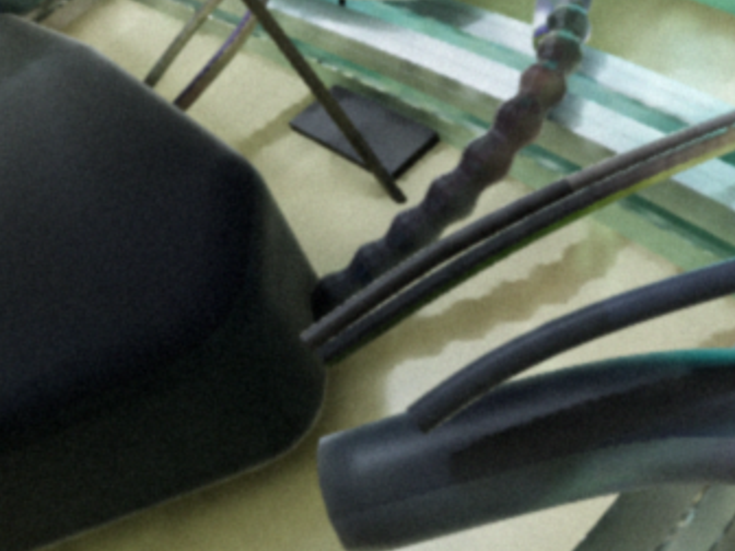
Estimate how far from the lens the dark beaded tube at x=493, y=156 is. (in mm)
Roughly 202 millimeters from the viewpoint.
Let me know the depth of the black rounded box at x=7, y=331. (in mm)
Around 183 millimeters.
how far away is the spot at x=232, y=40 from the camera in this shot
(in mm)
The spot at x=232, y=40 sits about 293 millimeters away.
